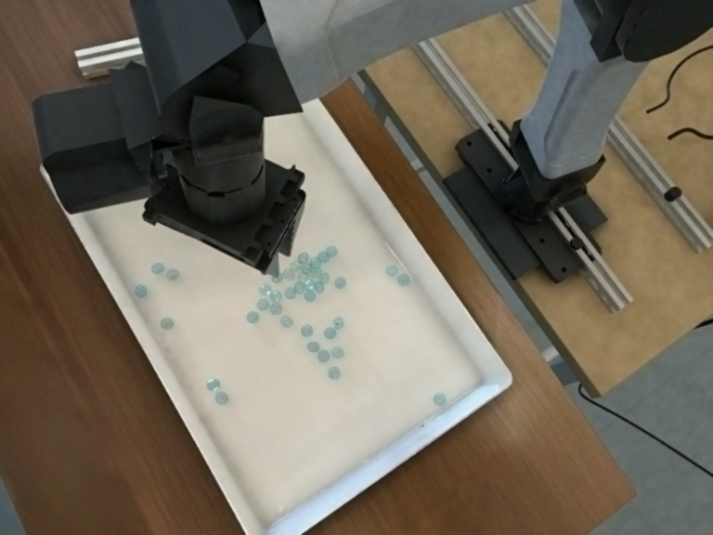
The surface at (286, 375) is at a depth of 54.4 cm.
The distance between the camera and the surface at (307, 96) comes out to 30.9 cm.
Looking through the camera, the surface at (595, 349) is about 67.7 cm away.
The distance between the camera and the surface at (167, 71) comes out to 27.5 cm.
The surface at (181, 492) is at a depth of 50.6 cm.
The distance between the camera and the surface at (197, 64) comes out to 27.2 cm.
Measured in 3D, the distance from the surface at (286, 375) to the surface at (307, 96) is 29.8 cm.
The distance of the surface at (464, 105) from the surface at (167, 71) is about 51.6 cm.
